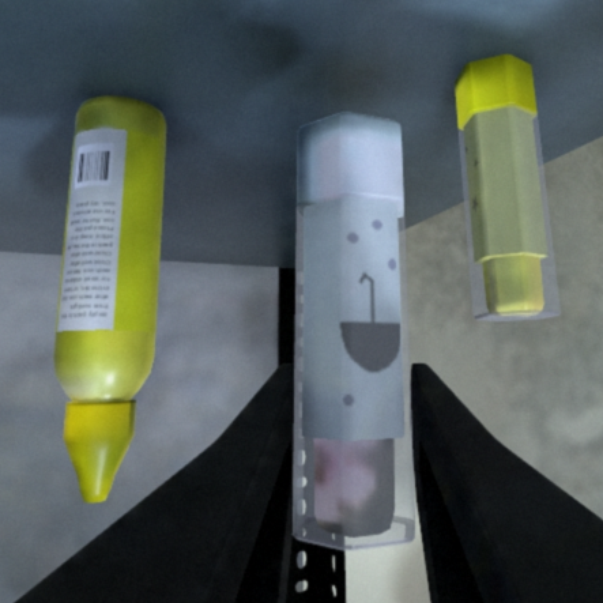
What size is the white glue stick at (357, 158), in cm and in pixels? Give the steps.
Real size ≈ 2.1 cm
Endpoints: (296, 159), (402, 158)
Size in pixels = √((402 - 296)² + (159 - 158)²) = 106 px
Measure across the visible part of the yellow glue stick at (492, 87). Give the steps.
Real size ≈ 2.3 cm
Endpoints: (456, 94), (533, 81)
Size in pixels = √((533 - 456)² + (94 - 81)²) = 78 px
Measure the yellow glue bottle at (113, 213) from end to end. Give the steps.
Real size ≈ 9.4 cm
Endpoints: (100, 402), (122, 96)
Size in pixels = √((122 - 100)² + (402 - 96)²) = 307 px
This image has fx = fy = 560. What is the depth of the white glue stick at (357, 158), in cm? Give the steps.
Distance = focal length · real size / size in pixels = 560 · 2.1 / 106 = 11.1 cm
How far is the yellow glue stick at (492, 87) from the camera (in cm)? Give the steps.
Distance = focal length · real size / size in pixels = 560 · 2.3 / 78 = 16.5 cm
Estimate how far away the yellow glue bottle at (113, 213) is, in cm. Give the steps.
Distance = focal length · real size / size in pixels = 560 · 9.4 / 307 = 17.1 cm
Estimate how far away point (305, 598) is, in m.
0.433
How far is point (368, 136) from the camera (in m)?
0.107
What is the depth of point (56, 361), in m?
0.164
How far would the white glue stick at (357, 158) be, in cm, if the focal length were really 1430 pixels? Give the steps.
Distance = focal length · real size / size in pixels = 1430 · 2.1 / 106 = 28.3 cm
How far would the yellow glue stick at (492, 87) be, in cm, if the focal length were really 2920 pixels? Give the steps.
Distance = focal length · real size / size in pixels = 2920 · 2.3 / 78 = 86.1 cm
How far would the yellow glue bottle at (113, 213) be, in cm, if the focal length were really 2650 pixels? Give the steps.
Distance = focal length · real size / size in pixels = 2650 · 9.4 / 307 = 81.1 cm
